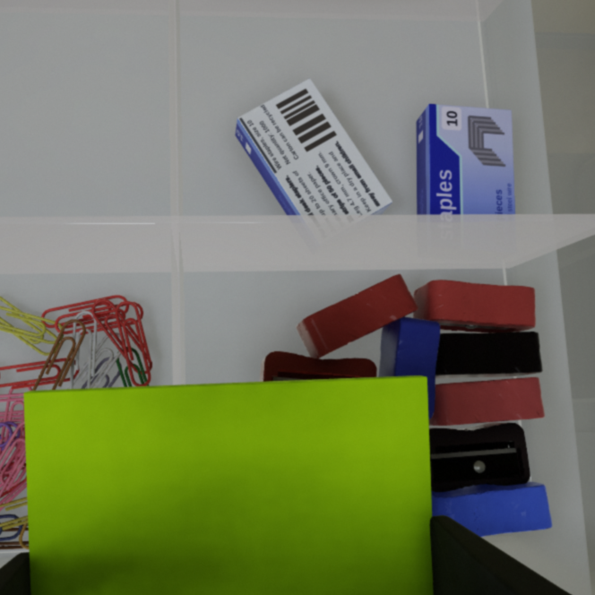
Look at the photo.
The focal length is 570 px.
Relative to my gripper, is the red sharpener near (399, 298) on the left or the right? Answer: Should be right.
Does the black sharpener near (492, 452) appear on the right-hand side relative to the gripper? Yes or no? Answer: Yes.
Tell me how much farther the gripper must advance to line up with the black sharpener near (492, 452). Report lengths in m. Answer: 0.061 metres along the approach axis.
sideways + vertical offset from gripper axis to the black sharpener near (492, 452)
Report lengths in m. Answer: You'd move 0.081 metres to the right and 0.020 metres down.
